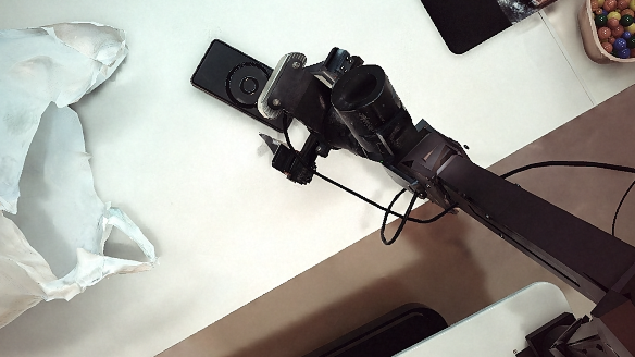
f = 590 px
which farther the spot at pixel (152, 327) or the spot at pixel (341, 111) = The spot at pixel (152, 327)
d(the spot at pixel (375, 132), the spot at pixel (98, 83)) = 390 millimeters
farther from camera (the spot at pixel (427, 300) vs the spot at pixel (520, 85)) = The spot at pixel (427, 300)
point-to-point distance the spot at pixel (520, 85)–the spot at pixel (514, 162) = 805 millimeters
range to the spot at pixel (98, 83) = 760 millimeters
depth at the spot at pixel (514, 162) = 1567 millimeters
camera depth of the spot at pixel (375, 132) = 587 millimeters
